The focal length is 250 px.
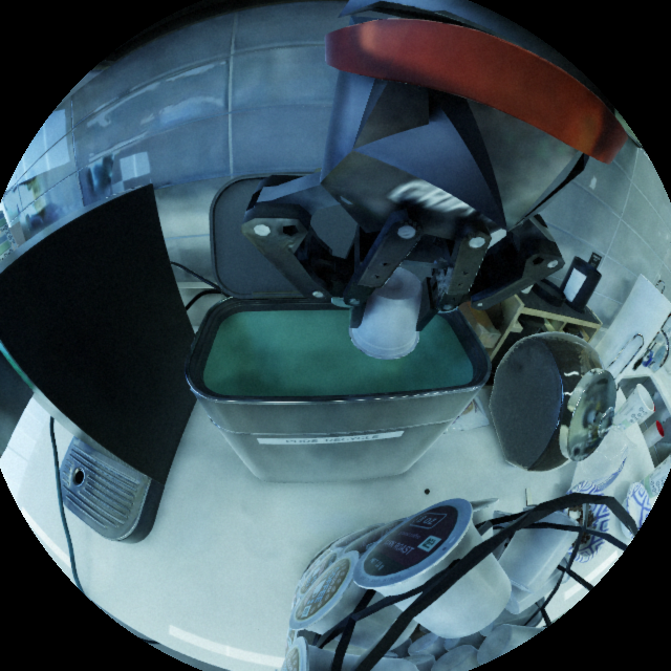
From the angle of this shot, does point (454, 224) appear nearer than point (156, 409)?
Yes

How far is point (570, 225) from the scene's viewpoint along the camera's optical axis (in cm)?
29.9

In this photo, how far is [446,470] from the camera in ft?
1.001

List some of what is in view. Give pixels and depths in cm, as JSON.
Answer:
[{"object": "coffee maker", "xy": [92, 376], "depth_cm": 15.2}, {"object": "black wire coffee pod carousel", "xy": [340, 612], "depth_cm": 5.2}, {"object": "paper towel roll", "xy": [610, 340], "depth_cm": 36.7}]

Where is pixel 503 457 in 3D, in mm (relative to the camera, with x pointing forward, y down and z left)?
(312, 203, -279)

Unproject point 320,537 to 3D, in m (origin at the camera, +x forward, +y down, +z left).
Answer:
(0.236, 0.249, 0.019)

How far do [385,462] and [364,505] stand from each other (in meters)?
0.084

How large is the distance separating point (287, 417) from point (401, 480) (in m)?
0.237

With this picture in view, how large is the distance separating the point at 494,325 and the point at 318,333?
28.4cm

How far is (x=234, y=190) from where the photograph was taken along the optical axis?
0.588ft

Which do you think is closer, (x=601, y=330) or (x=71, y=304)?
(x=71, y=304)

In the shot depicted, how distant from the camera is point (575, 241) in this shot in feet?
1.042

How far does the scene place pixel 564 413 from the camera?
203 mm

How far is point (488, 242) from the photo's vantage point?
0.070 meters

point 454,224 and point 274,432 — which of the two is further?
point 274,432

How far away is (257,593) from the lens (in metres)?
0.168

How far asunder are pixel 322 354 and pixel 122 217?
266mm

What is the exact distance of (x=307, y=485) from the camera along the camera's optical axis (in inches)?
11.30
